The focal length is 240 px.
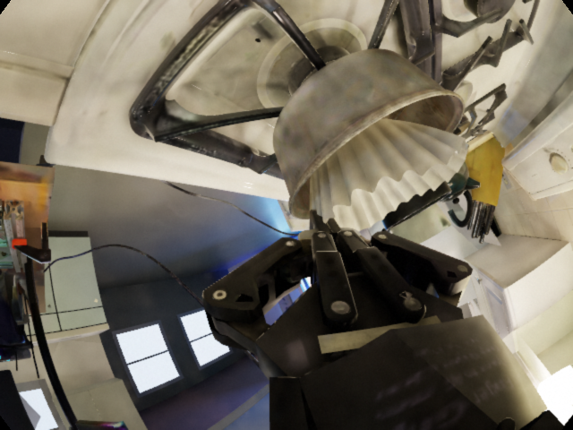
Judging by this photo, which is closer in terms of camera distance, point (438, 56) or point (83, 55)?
point (83, 55)

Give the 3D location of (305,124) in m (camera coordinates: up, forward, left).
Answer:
(0.051, 0.130, -0.011)

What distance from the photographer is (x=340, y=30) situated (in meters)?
0.156

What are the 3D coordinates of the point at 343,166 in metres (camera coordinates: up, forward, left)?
(0.029, 0.139, -0.034)

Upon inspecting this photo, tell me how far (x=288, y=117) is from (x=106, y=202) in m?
1.997

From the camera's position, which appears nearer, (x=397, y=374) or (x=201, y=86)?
(x=397, y=374)

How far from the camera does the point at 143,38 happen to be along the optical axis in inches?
3.32

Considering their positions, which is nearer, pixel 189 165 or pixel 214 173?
pixel 189 165

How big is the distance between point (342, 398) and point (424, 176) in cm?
21.2

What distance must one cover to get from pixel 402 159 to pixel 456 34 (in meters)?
0.152

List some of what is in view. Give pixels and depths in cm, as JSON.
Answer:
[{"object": "burner grate", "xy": [157, 111], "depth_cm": 13.0}, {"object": "small metal pot", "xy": [373, 94], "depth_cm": 10.6}, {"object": "cabinet", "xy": [499, 288], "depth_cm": 54.6}]

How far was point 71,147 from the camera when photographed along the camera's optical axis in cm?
11.1

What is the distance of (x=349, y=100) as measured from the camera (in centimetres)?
11.1

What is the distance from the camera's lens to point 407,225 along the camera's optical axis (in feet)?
2.082

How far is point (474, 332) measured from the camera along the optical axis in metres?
0.041

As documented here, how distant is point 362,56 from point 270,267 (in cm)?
13.0

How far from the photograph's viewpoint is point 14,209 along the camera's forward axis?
206mm

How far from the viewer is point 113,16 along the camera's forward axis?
6.2 cm
